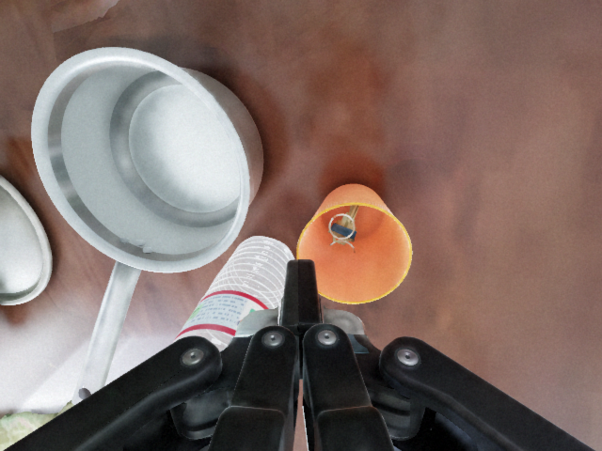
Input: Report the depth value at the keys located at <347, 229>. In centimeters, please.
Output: 28 centimeters
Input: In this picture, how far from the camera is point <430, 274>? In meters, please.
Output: 0.31 meters
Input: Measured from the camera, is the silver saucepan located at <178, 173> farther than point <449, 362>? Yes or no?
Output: Yes
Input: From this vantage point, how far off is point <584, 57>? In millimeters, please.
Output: 223 millimeters
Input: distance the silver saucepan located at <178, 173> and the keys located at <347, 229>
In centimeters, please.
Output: 16 centimeters
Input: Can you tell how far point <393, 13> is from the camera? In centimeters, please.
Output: 23 centimeters
